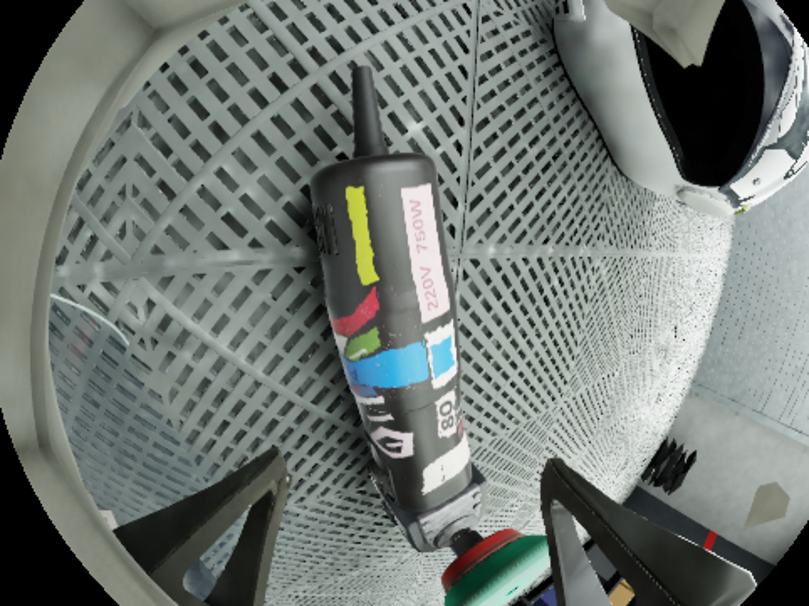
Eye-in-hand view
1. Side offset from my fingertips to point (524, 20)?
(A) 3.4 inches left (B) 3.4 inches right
B
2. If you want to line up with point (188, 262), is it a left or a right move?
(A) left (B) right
A
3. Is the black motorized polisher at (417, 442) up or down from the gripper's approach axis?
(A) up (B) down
B
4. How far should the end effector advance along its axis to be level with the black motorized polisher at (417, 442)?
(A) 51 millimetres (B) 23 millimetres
A
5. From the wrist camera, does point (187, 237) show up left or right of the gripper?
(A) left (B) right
A
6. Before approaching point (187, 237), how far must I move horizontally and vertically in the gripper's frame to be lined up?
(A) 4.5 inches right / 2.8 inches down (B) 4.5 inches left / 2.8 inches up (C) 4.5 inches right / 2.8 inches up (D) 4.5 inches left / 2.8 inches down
B
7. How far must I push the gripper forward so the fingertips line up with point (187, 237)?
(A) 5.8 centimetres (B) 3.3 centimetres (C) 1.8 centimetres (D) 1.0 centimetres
A
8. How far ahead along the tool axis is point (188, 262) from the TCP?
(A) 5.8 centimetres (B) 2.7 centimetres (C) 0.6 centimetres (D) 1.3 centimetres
A
